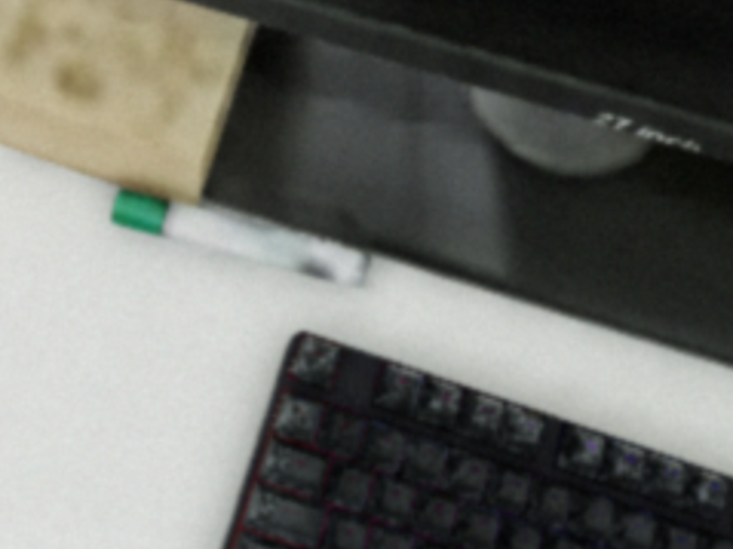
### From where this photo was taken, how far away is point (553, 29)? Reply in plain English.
Relative to the camera, point (553, 29) sits at a depth of 11.3 in.

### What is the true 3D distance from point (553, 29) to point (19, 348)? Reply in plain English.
distance from point (553, 29) to point (19, 348) is roughly 10.4 in

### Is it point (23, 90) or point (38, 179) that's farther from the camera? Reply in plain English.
Measured from the camera, the farther of point (23, 90) and point (38, 179) is point (38, 179).

